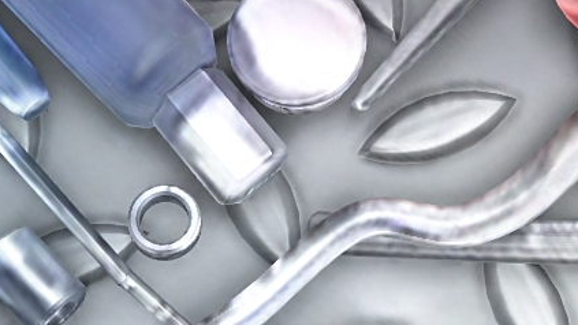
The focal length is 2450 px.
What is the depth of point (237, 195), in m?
0.406
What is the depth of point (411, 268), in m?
0.413
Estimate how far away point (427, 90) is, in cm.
42.6
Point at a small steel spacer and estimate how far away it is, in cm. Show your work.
Location: (23, 291)
Opposite edges: (5, 305), (57, 257)
Size in the image = √((57 - 5)² + (305 - 257)²) = 71 px
True size ≈ 1.1 cm
Distance from the camera = focal length · true size / size in the image = 2450 · 1.1 / 71 = 38.0 cm
